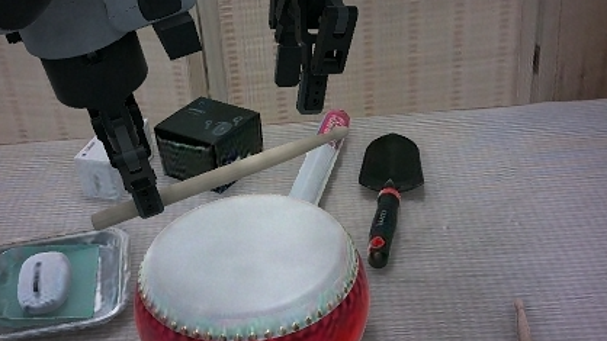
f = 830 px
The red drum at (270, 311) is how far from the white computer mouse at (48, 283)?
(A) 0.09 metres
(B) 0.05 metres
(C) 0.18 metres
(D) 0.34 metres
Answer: D
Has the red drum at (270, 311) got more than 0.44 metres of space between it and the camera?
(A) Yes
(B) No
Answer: A
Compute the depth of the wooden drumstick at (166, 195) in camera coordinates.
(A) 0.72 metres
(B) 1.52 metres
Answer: A
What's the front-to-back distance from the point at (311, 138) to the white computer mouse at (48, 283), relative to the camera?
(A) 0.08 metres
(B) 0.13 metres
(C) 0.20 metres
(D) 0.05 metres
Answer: C
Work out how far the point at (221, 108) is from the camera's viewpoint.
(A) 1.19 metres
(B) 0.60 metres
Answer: A
